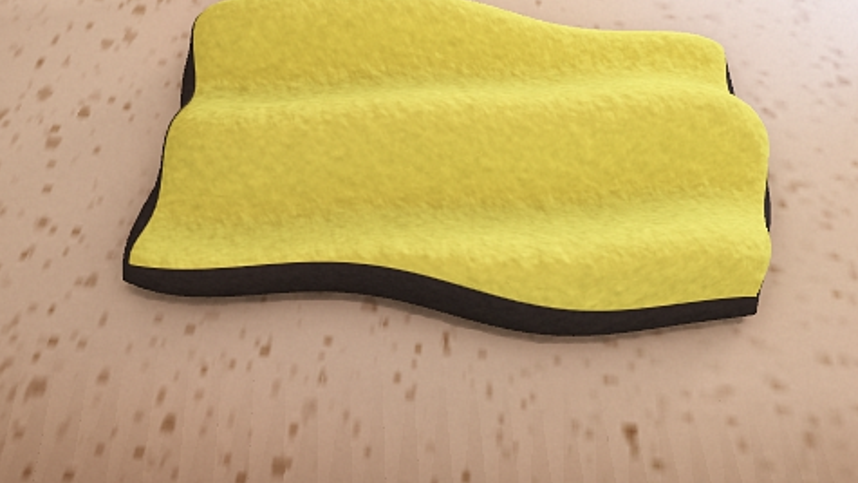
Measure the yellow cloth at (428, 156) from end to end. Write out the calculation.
Real size: about 24.3 cm
Edge pixels: (168, 129), (769, 192)
Size in the image = sqrt((769 - 168)^2 + (192 - 129)^2) = 604 px
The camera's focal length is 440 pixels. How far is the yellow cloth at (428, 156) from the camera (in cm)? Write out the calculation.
Distance = focal length * real size / size in the image = 440 * 24.3 / 604 = 17.7 cm
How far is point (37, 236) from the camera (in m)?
0.177
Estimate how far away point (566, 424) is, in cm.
16.5
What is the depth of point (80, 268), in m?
0.174
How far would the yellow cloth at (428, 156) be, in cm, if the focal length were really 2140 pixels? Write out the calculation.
Distance = focal length * real size / size in the image = 2140 * 24.3 / 604 = 86.1 cm
